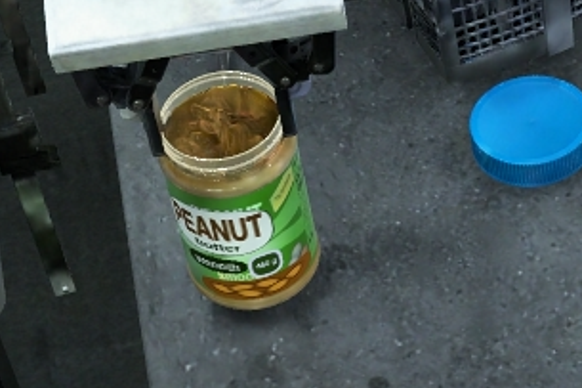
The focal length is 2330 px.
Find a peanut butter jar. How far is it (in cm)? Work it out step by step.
Position in the image: (231, 190)
Opposite edges: (207, 74), (270, 306)
Size in pixels = √((270 − 207)² + (306 − 74)²) = 240 px
Real size ≈ 13.4 cm
Depth = focal length × real size ÷ size in pixels = 2330 × 13.4 ÷ 240 = 130.1 cm
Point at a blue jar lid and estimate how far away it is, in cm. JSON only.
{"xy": [539, 150], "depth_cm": 134.0}
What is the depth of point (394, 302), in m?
1.31
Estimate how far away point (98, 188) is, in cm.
275.4
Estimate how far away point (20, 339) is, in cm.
261.9
